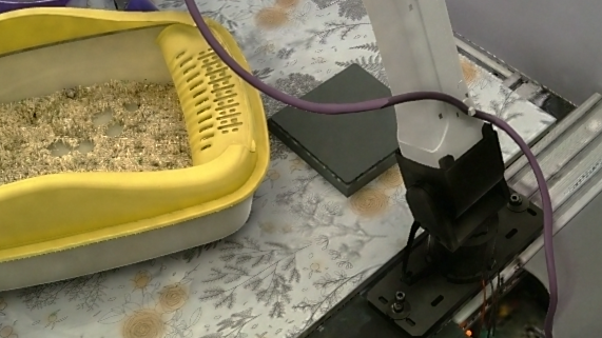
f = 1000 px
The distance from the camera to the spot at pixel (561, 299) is 94.7 cm.
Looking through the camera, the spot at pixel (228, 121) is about 97.1 cm away.
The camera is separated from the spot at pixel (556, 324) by 92.9 cm.
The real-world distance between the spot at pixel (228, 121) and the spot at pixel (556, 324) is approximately 36.8 cm.
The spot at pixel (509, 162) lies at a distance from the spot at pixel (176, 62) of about 36.8 cm.
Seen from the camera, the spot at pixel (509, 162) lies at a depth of 106.2 cm.
